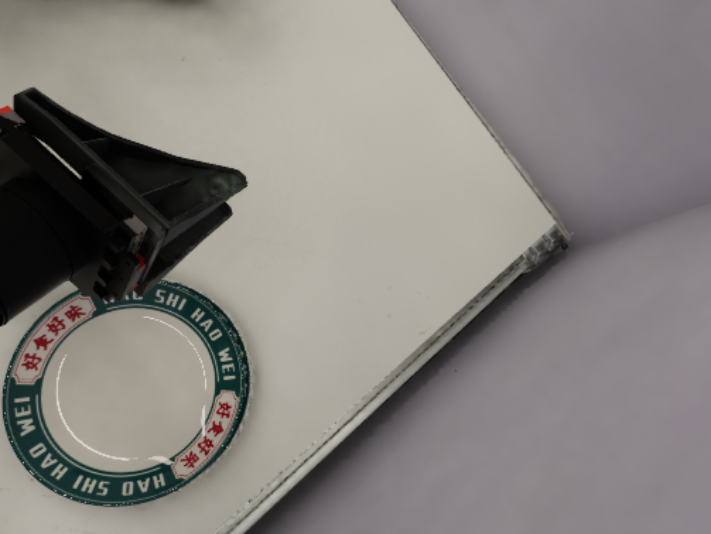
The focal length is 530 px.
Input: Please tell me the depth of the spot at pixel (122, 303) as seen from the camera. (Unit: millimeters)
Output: Around 502 mm.
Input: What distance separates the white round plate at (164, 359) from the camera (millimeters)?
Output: Around 511 mm.
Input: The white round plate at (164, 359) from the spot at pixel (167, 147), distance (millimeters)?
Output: Around 226 mm.
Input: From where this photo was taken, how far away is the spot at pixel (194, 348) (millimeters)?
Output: Around 521 mm.
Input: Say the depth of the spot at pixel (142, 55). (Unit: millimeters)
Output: Around 579 mm.
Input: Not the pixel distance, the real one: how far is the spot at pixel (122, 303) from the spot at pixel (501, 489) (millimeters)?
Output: Around 369 mm.
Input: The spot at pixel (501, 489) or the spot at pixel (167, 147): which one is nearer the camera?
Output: The spot at pixel (501, 489).
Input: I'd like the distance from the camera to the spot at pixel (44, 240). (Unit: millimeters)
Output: Around 250 mm.
